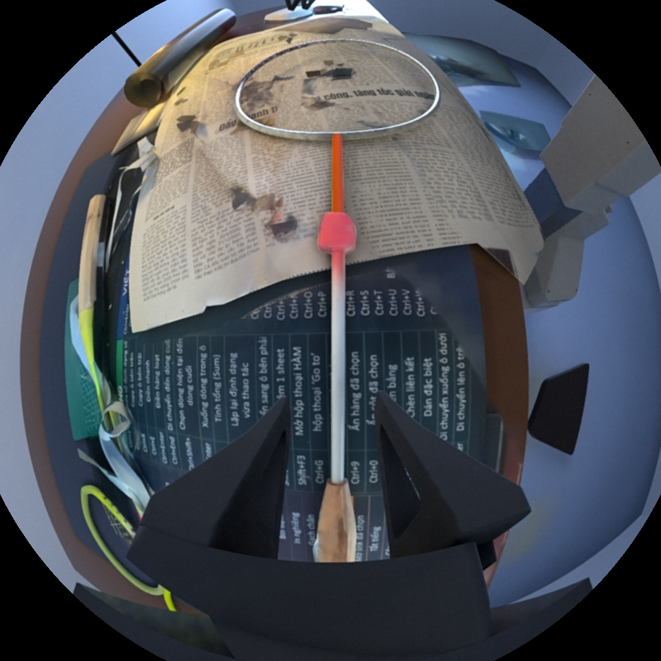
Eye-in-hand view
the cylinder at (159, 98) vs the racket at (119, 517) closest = the racket
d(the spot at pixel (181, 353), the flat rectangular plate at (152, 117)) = 40.5 cm
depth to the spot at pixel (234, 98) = 17.4 cm
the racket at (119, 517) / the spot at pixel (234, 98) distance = 46.4 cm
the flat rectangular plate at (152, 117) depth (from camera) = 23.2 cm
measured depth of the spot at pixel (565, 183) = 33.2 cm
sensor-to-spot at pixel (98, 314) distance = 17.4 cm
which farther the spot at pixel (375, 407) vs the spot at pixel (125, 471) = the spot at pixel (125, 471)
